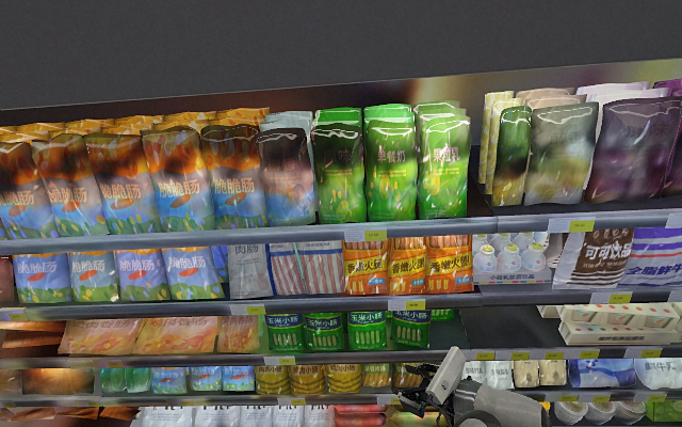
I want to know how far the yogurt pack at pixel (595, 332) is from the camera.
96.7 cm
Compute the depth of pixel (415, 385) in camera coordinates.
116.1 cm
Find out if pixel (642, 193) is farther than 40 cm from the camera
yes
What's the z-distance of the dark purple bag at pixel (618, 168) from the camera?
72.4 cm
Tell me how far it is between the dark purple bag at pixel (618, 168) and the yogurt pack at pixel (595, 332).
49.7 cm
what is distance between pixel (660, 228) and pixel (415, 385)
79.7 cm
